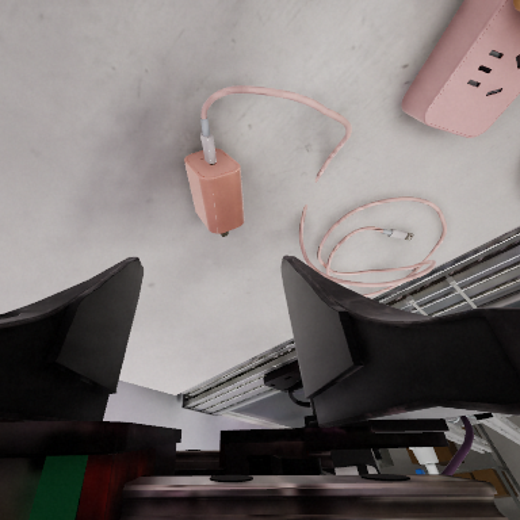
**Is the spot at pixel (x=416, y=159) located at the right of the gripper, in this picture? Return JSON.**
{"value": true}

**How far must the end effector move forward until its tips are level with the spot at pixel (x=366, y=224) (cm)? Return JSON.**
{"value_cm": 7.5}

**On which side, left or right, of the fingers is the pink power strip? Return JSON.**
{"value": "right"}

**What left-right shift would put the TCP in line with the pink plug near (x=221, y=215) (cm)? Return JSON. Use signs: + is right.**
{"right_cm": 0.6}

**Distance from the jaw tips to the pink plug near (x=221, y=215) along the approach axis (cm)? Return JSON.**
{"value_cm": 4.1}

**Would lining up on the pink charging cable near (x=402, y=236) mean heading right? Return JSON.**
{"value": true}

